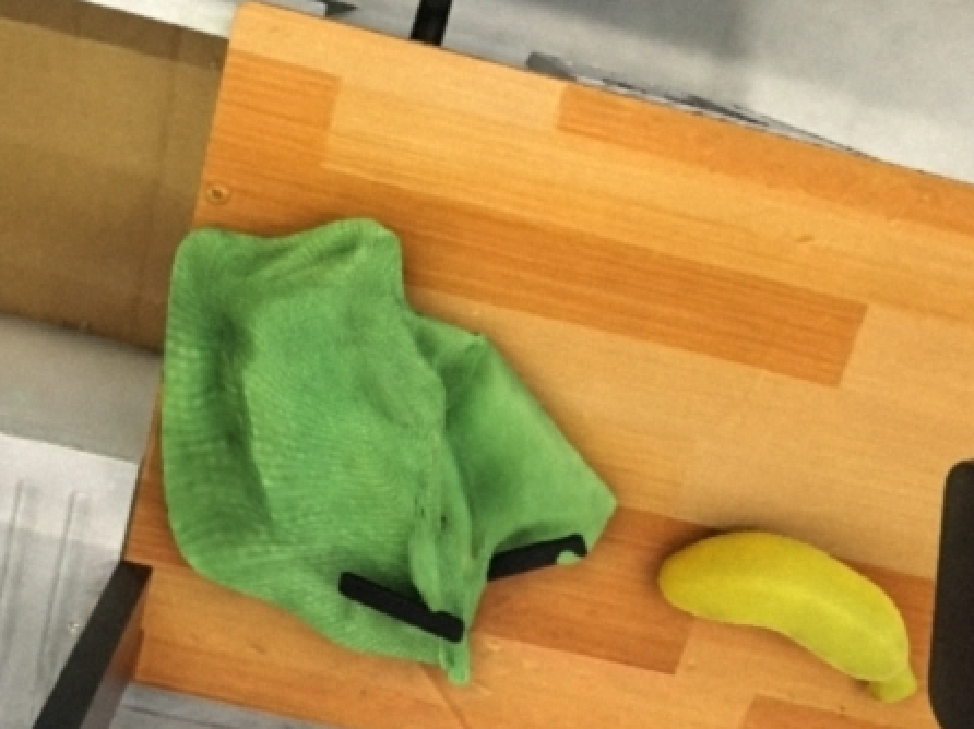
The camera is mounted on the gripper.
alignment offset from the tool axis to the yellow banana seen at column 769, row 596 (millimeters; positive means right and down) = [109, 141]
the yellow banana seen at column 769, row 596 depth (from camera) (millimeters) = 333
forward gap from the jaw tips along the tool axis to the green towel seen at column 324, row 411 (millimeters) = 212
claw tip to point column 817, row 350 distance (millimeters) = 285
end effector lateral offset to the green towel seen at column 324, row 411 (millimeters; use signs: + is right) = -33
point column 284, row 400 ahead of fingertips along the gripper's pointing direction (millimeters) = 208
